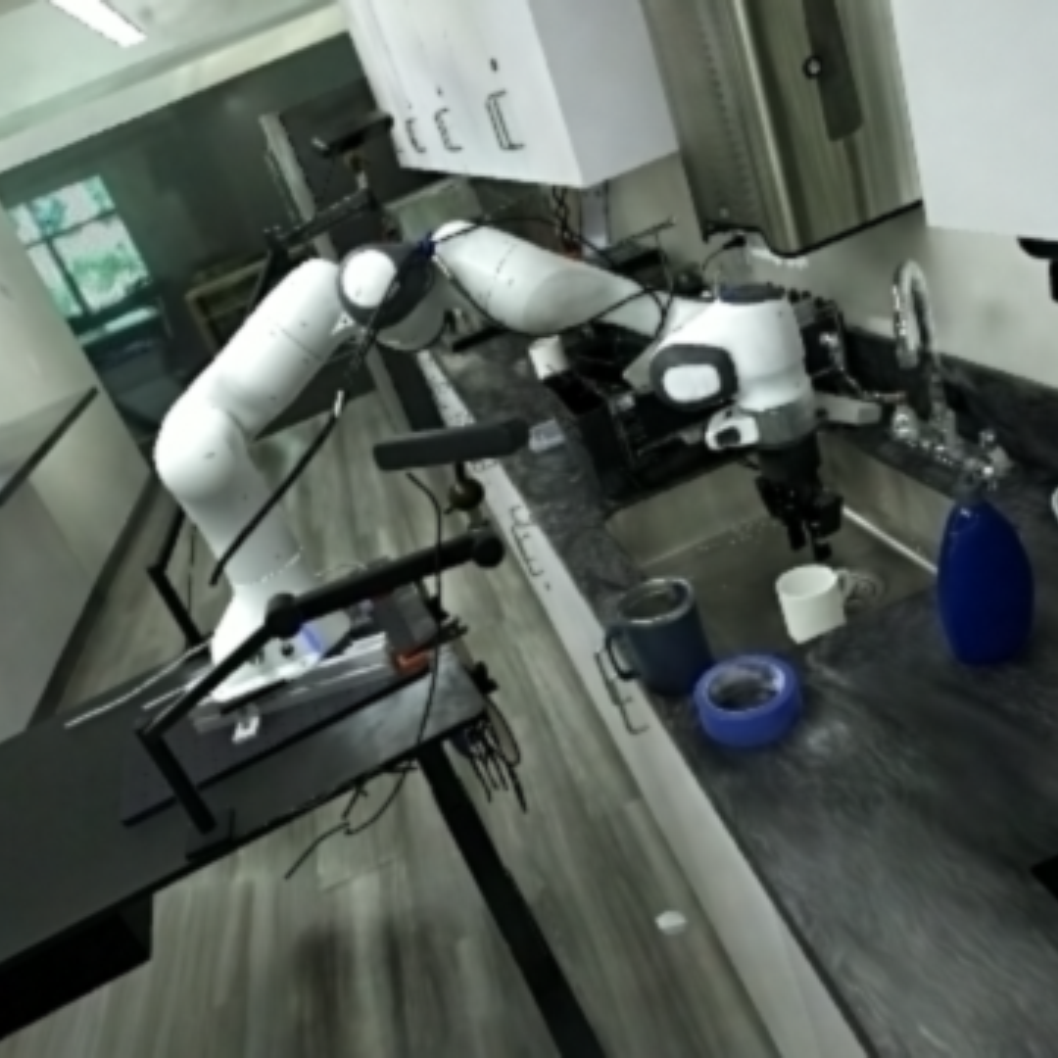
Query: I'm curious how wide the blue dish soap bottle at [1003, 621] is. Roughly is fine.
Result: 0.09 m
Query: How distant is the white cup at [818, 598] from the blue dish soap bottle at [1003, 621]? Roughly is fine.
Result: 0.34 m
